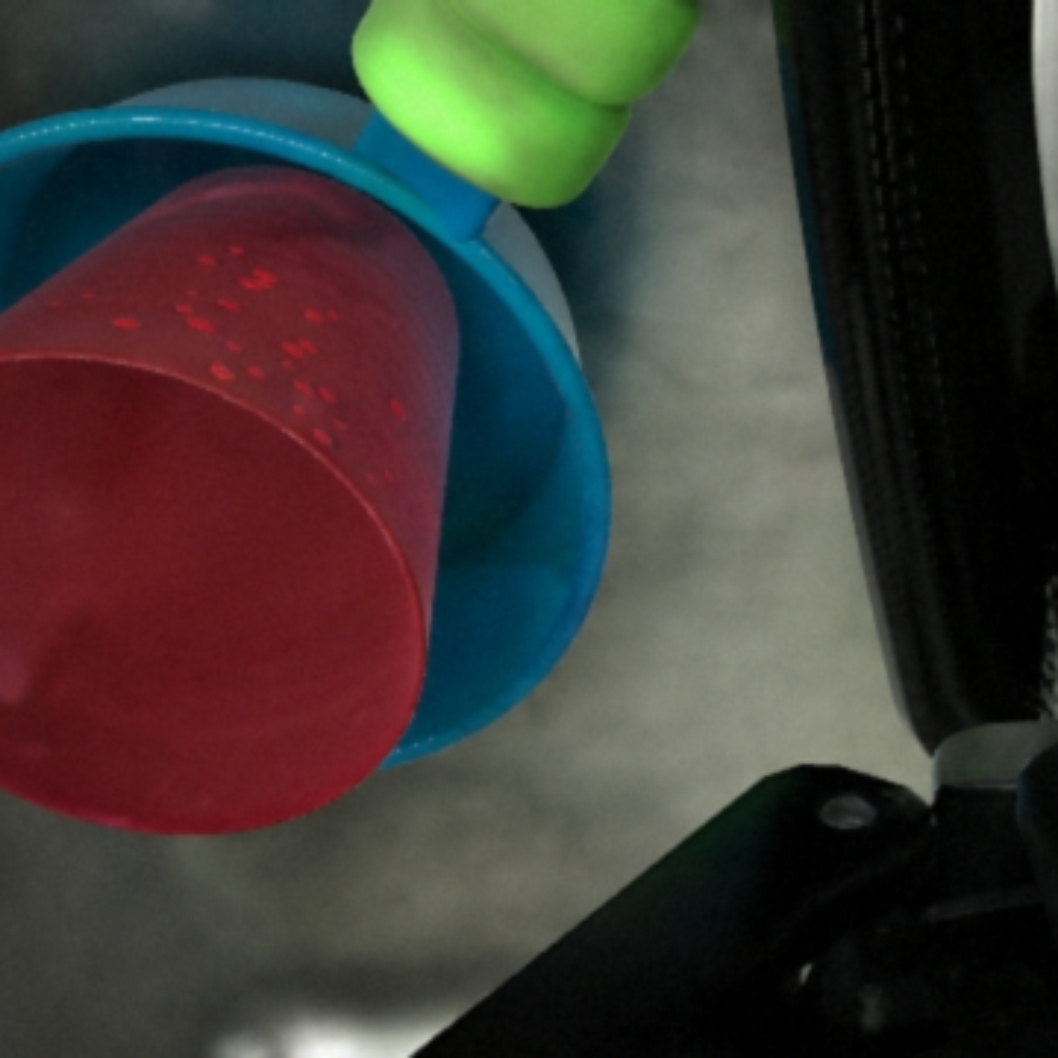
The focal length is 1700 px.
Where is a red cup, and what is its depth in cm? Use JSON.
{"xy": [121, 524], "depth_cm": 27.3}
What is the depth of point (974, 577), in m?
0.27
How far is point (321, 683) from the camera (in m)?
0.26
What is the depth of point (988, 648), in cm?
28.1
